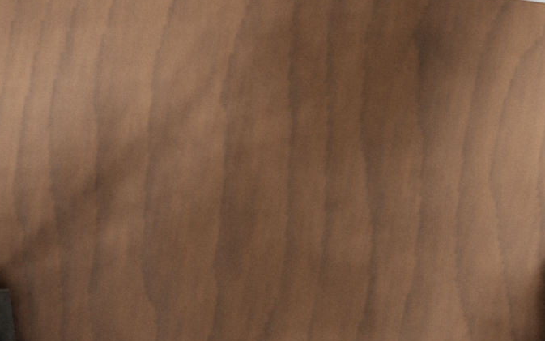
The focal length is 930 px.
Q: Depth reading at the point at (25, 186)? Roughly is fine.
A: 0.10 m
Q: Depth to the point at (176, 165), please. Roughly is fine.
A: 0.10 m
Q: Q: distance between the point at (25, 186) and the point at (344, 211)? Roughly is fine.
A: 0.03 m
